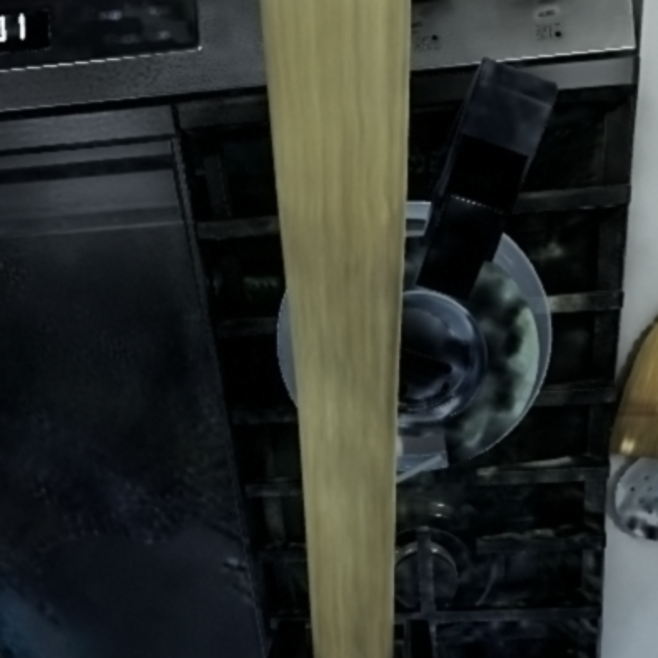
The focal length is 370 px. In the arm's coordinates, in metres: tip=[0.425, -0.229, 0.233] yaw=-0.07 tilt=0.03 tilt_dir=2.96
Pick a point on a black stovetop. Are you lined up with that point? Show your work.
Black stovetop: at (590, 468)
Where the gripper would land: (376, 397)
Offset right in the image ≈ 0.146 m
Offset up in the image ≈ -0.029 m
Image right, in the arm's axes = (cos(yaw), sin(yaw)) = (cos(-0.07), sin(-0.07)) = (0.998, -0.070)
Image up, in the arm's axes = (-sin(yaw), cos(yaw)) = (0.070, 0.998)
Move = offset right * image right + offset up * image up = 0.146 * (0.998, -0.070) + (-0.029) * (0.070, 0.998) = (0.144, -0.039) m
New position = tip + move = (0.425, -0.229) + (0.144, -0.039) = (0.569, -0.268) m
Distance to move = sqrt(0.144^2 + (-0.039)^2) = 0.149 m
Lined up (within 0.02 m)? 0.149 >= 0.02, so no
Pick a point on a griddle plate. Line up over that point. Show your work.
Griddle plate: at (91, 288)
Where the gripper would land: (376, 397)
Offset right in the image ≈ -0.183 m
Offset up in the image ≈ 0.090 m
Image right, in the arm's axes = (cos(yaw), sin(yaw)) = (cos(-0.07), sin(-0.07)) = (0.998, -0.070)
Image up, in the arm's axes = (-sin(yaw), cos(yaw)) = (0.070, 0.998)
Move = offset right * image right + offset up * image up = -0.183 * (0.998, -0.070) + 0.090 * (0.070, 0.998) = (-0.176, 0.103) m
New position = tip + move = (0.425, -0.229) + (-0.176, 0.103) = (0.249, -0.126) m
Distance to move = sqrt((-0.176)^2 + 0.103^2) = 0.204 m
Lined up before the move (within 0.02 m)? 0.204 >= 0.02, so no
